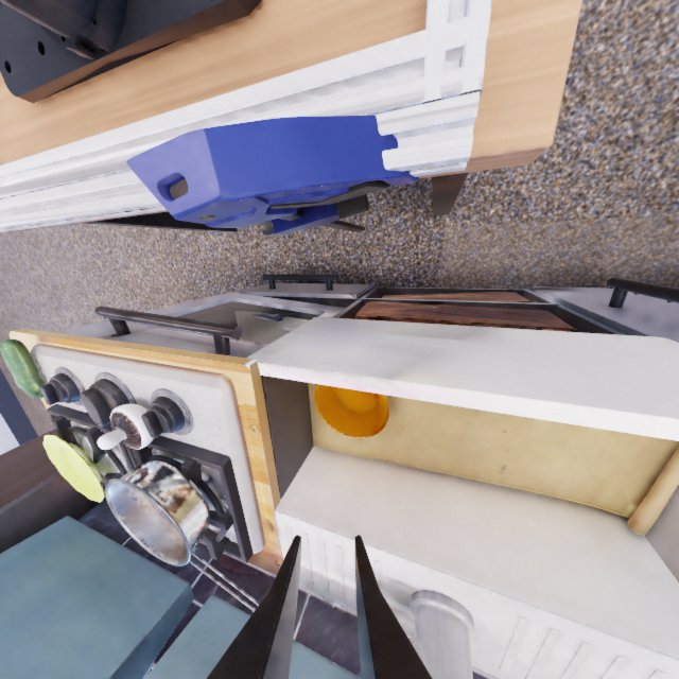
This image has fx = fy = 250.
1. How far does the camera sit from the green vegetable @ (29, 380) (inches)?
approx. 11.1 in
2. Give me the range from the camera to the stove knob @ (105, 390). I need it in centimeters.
approx. 23.3 cm
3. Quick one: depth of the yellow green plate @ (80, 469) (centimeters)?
approx. 29.5 cm
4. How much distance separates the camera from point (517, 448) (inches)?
approx. 9.4 in
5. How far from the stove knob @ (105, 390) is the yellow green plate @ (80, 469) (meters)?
approx. 0.152 m
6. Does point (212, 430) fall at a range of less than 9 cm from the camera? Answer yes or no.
no
